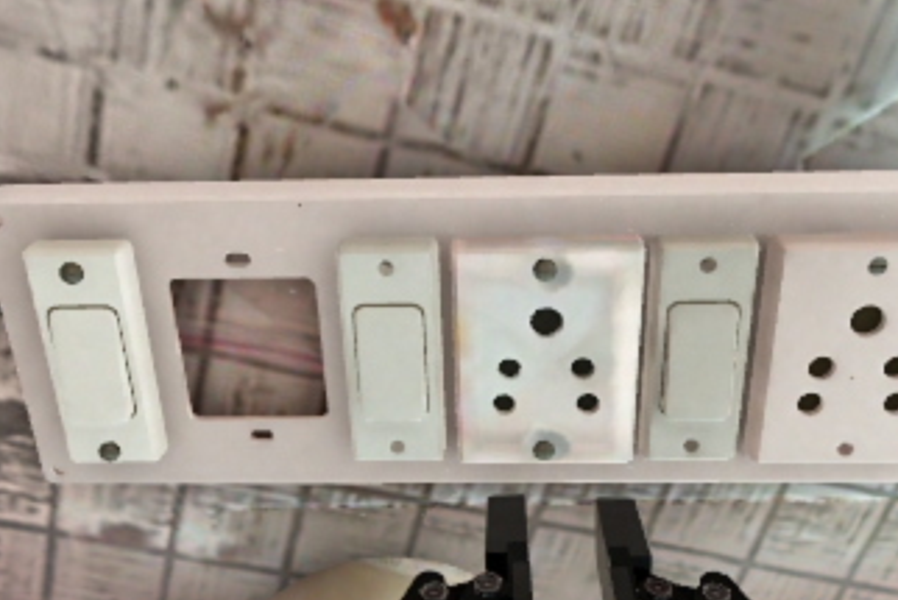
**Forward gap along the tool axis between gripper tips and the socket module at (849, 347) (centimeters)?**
2.0

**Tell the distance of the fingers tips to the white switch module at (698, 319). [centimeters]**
5.4

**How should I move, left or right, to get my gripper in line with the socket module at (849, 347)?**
right

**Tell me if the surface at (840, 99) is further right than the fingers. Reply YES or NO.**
YES

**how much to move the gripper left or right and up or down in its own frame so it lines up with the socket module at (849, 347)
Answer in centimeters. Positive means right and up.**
(6.5, 3.2)

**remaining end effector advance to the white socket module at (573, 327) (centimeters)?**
2.0

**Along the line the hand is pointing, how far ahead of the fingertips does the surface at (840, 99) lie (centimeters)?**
5.3

